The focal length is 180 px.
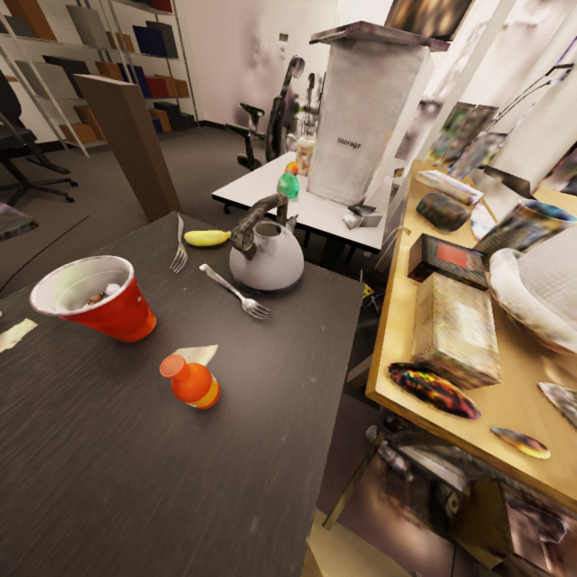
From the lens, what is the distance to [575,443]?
0.21m

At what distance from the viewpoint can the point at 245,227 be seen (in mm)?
233

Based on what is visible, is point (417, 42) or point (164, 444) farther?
point (417, 42)

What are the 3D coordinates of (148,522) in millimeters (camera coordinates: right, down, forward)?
(-121, 201, 156)

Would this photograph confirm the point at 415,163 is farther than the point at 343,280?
Yes

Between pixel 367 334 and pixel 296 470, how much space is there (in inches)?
42.75

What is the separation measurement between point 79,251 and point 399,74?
204.1 centimetres

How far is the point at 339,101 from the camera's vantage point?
582 mm

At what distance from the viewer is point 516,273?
10.76 inches

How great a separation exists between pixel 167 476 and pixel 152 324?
173 millimetres

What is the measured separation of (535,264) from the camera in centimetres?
27.1

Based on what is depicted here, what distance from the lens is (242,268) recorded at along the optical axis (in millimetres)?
294

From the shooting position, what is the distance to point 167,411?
0.675ft

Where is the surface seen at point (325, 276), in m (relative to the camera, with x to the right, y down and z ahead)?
(0.077, -0.025, 0.373)

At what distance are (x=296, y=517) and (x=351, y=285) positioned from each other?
1.038 feet

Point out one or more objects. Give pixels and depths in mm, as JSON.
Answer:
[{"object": "grey storage bin", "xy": [359, 162], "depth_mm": 654}, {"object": "small box", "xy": [462, 310], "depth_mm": 260}, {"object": "gray kettle", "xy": [277, 250], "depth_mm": 284}]

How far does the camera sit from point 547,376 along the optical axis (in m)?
0.26

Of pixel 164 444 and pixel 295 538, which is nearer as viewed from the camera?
pixel 295 538
